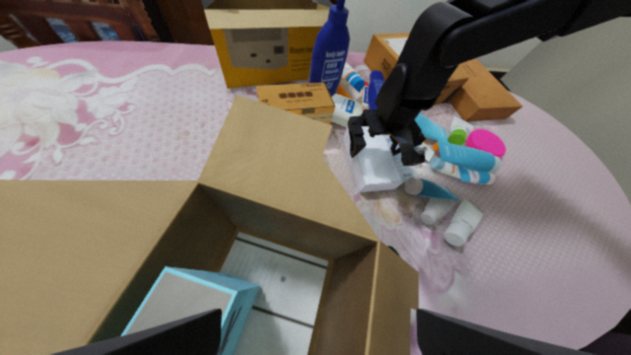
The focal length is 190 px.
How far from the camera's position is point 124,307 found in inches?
5.87

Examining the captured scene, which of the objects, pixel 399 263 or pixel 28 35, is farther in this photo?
pixel 28 35

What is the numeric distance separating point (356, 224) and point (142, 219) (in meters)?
0.19

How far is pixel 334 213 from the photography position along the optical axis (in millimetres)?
192

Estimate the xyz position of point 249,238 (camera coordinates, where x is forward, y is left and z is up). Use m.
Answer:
(0.318, 0.111, -0.102)

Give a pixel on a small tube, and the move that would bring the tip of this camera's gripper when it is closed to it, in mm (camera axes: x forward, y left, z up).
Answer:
(473, 175), offset (403, -402, 67)

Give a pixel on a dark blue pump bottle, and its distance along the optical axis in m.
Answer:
(329, 60), 0.433 m

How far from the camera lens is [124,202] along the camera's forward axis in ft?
0.52

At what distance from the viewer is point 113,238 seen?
0.15 m

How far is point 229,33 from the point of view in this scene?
0.41 meters

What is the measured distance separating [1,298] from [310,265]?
0.28 m

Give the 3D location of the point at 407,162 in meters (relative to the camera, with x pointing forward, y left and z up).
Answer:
(0.309, -0.151, 0.025)

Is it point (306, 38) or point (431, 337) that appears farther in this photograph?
point (306, 38)

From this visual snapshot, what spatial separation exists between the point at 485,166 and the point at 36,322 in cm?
70.8

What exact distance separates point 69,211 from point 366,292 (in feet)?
0.82

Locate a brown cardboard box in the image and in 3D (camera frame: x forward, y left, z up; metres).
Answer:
[472,100], at (0.577, -0.483, 0.238)

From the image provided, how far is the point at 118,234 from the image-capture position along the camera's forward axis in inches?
5.94

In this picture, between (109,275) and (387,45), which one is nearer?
(109,275)

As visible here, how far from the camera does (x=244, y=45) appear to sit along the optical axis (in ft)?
1.47

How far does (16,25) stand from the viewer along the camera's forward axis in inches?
19.60
